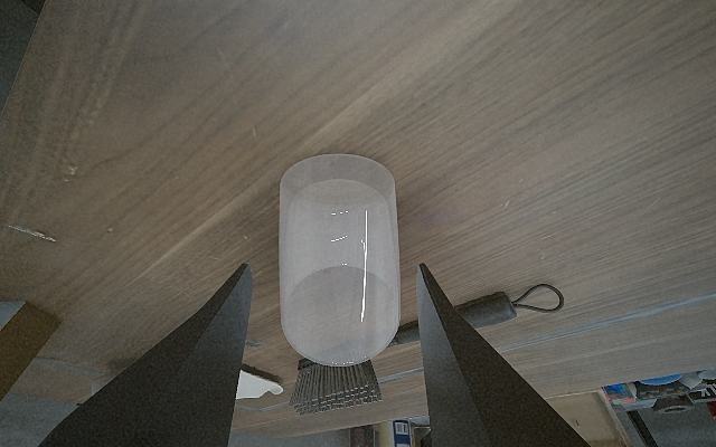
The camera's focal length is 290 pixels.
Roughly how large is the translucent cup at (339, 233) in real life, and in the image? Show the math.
True size ≈ 12.2 cm
Edge pixels: (339, 154), (339, 366)
Apparent size = 366 − 154 = 212 px
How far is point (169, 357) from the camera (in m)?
0.082
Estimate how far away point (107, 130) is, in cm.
15.3
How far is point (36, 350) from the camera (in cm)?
28.3
